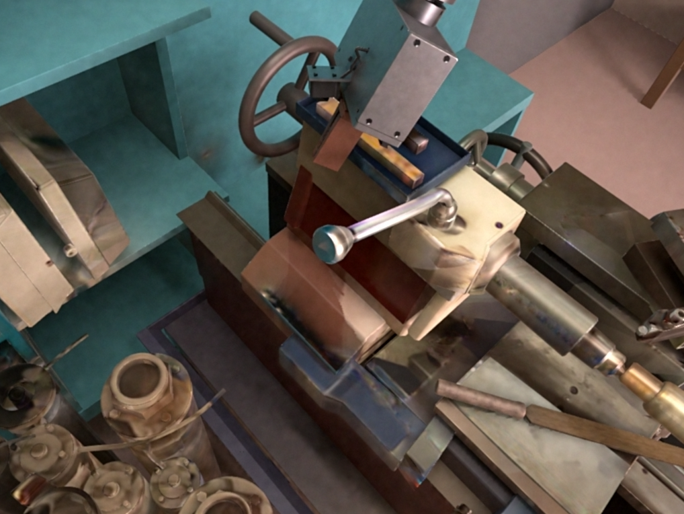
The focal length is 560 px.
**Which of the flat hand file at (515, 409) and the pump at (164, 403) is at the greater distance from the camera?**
pump

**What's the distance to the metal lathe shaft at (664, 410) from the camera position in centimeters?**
50.6

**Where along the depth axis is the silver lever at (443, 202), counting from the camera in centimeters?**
52.4

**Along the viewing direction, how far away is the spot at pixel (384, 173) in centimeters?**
58.0

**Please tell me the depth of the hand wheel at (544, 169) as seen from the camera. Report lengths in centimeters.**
94.3

